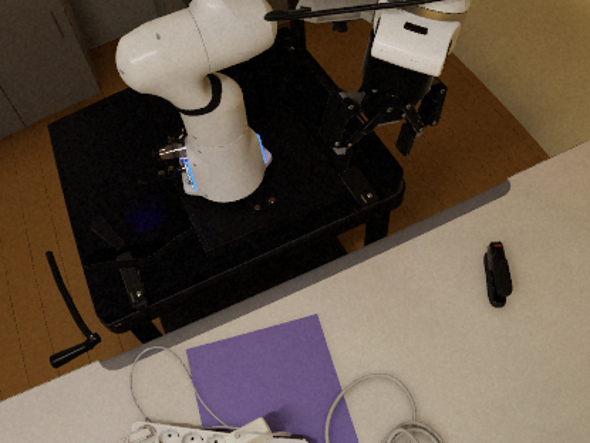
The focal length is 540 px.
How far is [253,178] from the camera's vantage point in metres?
1.027

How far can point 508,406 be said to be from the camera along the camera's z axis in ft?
2.849

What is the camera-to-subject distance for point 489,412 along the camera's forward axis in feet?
2.843

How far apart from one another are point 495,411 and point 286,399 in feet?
1.230

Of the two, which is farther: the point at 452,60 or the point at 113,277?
the point at 452,60

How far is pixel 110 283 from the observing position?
99.0 centimetres

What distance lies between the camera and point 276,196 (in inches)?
41.03

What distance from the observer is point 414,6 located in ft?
1.461

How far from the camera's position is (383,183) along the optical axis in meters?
1.068

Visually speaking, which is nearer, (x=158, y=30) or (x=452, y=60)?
(x=158, y=30)

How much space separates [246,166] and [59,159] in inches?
19.74

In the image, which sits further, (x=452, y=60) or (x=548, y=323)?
(x=452, y=60)

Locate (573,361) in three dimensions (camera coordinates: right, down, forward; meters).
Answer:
(0.529, 0.259, 0.899)

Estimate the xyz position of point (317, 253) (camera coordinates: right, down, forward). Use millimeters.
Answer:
(73, 102, 1719)

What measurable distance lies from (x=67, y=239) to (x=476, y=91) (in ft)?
6.010

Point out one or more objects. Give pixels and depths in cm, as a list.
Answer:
- black stapler (496,270): 95.4 cm
- tangled white cables (390,442): 82.5 cm

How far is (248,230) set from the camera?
3.297 ft

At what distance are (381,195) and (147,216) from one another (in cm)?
47.8
